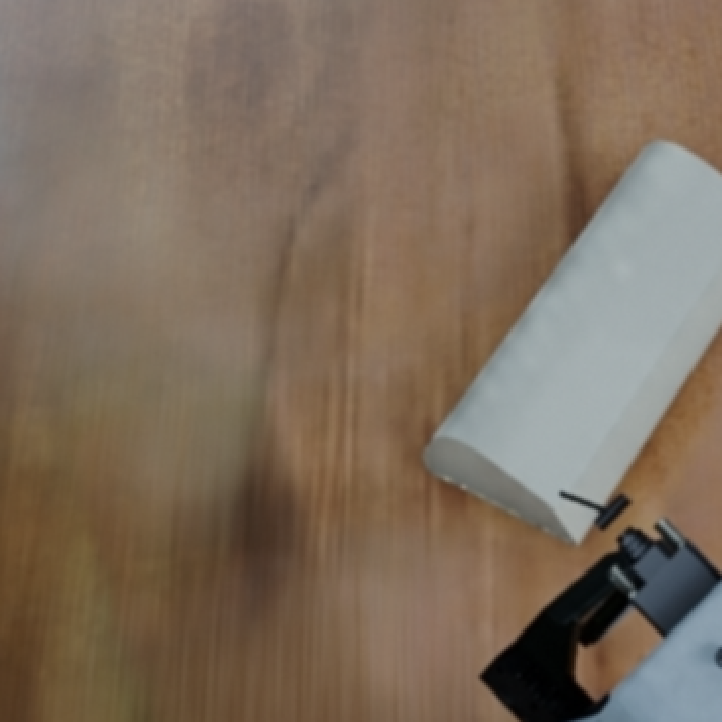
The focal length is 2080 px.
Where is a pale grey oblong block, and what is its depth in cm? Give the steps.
Location: (566, 379)
Opposite edges: (536, 296), (678, 389)
Apparent size = √((678 - 536)² + (389 - 296)²) = 170 px
Real size ≈ 6.6 cm
Distance from the camera = focal length · real size / apparent size = 2080 · 6.6 / 170 = 80.8 cm
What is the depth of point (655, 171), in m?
0.837
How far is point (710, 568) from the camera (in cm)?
54.3
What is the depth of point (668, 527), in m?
0.549
